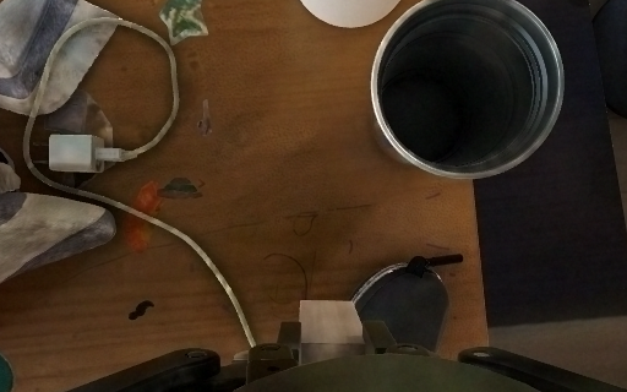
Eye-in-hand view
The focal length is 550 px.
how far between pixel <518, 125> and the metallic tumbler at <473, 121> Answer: 7.6 centimeters
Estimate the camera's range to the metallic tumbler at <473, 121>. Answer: 38.8 centimeters
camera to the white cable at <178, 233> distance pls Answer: 39.9 centimeters
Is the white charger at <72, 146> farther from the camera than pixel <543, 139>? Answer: Yes
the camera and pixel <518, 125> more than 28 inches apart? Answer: No
